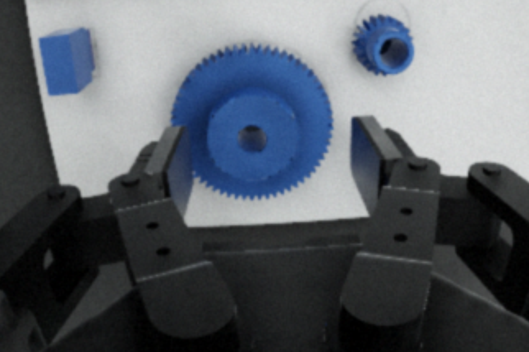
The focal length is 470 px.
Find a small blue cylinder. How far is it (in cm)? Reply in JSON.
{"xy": [385, 28], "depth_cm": 15.8}
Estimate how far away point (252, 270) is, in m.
0.08
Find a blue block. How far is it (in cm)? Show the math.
Location: (69, 69)
Edges: (63, 29), (72, 93)
Span in pixels = sqrt((72 - 63)^2 + (93 - 29)^2) = 65 px
Physical span ≈ 2.2 cm
Depth = focal length * physical span / span in pixels = 470 * 2.2 / 65 = 15.9 cm
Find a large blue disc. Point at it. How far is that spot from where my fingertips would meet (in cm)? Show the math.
Where the fingertips would meet: pixel (271, 151), depth ≈ 15.4 cm
Large blue disc: pixel (217, 112), depth ≈ 16.3 cm
Forward = object depth - fingertip depth = 16.3 - 15.4 = 0.9 cm
Right of the fingertips ≈ -1.8 cm
Down from the fingertips ≈ -1.3 cm
Straight-line distance = sqrt(forward^2 + right^2 + down^2) = sqrt(0.9^2 + (-1.8)^2 + (-1.3)^2) = 2.4 cm
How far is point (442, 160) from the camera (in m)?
0.19
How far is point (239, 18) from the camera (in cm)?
17.2
